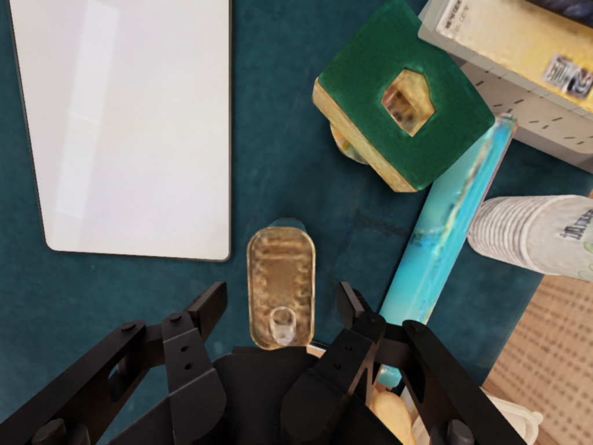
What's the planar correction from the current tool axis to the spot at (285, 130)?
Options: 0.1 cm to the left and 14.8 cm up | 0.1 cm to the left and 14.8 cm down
0.1 cm to the left and 14.8 cm up
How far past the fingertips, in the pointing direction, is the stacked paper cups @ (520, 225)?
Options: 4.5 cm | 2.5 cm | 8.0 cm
2.5 cm
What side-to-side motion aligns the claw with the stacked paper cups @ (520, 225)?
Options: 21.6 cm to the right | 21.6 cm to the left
21.6 cm to the right
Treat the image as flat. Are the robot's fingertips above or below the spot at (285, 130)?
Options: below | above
below
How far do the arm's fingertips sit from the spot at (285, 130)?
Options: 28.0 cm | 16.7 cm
16.7 cm
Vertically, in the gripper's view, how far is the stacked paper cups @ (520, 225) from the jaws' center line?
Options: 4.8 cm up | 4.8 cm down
4.8 cm up
